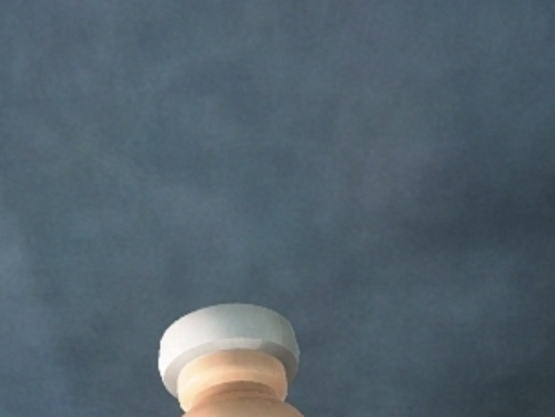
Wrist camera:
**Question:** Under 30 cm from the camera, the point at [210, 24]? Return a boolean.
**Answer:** true

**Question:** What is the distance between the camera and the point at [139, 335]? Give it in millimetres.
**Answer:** 197 mm or so.

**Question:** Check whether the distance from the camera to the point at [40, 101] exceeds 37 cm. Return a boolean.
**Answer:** false

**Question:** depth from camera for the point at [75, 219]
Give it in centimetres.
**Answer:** That's 17.1 cm.

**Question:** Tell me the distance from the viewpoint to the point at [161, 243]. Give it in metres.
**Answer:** Somewhere near 0.178 m.

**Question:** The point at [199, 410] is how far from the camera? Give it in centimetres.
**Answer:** Depth: 11.6 cm.

